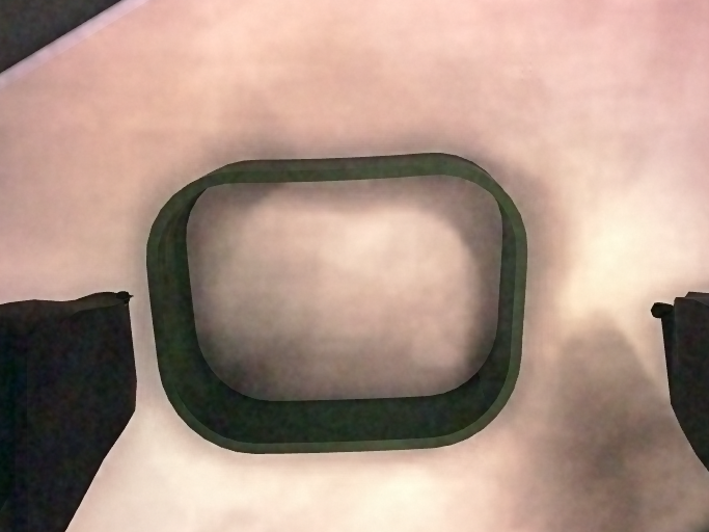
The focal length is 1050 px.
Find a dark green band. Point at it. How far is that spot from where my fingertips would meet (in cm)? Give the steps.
Where the fingertips would meet: pixel (393, 321), depth: about 12.6 cm
Dark green band: pixel (352, 417), depth: about 14.3 cm
Forward = object depth - fingertip depth = 14.3 - 12.6 = 1.7 cm
Right of the fingertips: about -0.6 cm
Down from the fingertips: about 1.4 cm
Distance = sqrt(forward^2 + right^2 + down^2) = sqrt(1.7^2 + (-0.6)^2 + 1.4^2) = 2.3 cm
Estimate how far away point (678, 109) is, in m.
0.146
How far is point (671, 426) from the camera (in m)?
0.153
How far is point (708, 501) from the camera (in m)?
0.155
